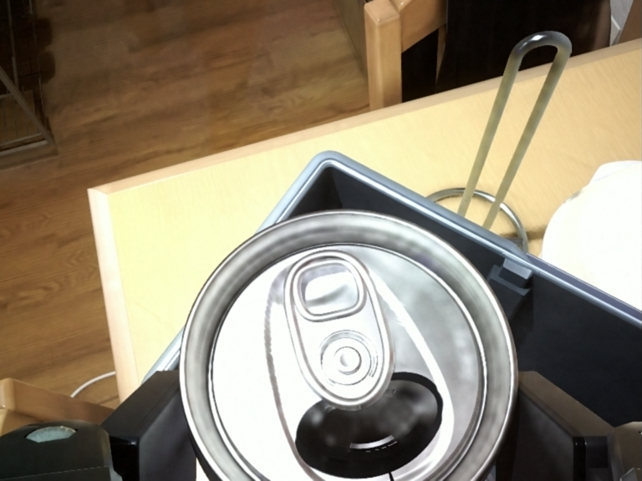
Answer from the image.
> Which is the far one, the metal paper towel holder at (505, 185) or point (493, 296)? Tell me briefly.
Looks like the metal paper towel holder at (505, 185).
> Calculate the distance from point (31, 122) to the metal paper towel holder at (505, 185). (in m) Tell me briefly.
Around 1.568 metres.
> How far from point (8, 195) is point (491, 345)? (in m) Tell me briefly.
Close to 1.773 metres.
> What's the z-distance of point (492, 131) from the camera? (in m) Tell me briefly.
Its depth is about 0.484 metres.
> Of point (68, 314) and point (31, 122), which has the smaller depth? Tell me briefly.
Point (68, 314) is nearer.
> Give the depth of point (8, 195) relative to the camera. (in m) Tell me briefly.
Somewhere near 1.659 metres.
